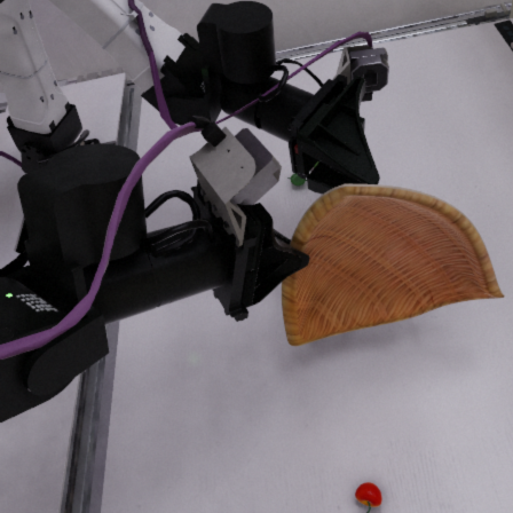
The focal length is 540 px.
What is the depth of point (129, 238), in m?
0.354
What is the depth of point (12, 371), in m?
0.307
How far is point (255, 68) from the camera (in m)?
0.536
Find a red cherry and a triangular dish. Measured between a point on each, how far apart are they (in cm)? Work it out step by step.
Red cherry: pixel (362, 494), depth ≈ 50.5 cm
Triangular dish: pixel (386, 234), depth ≈ 52.4 cm
Gap in the image plane ≈ 24.4 cm
Depth gap = 52.4 - 50.5 = 1.9 cm
Straight-line distance = √(gap in the image plane² + depth gap²) = √(24.4² + 1.9²) = 24.5 cm
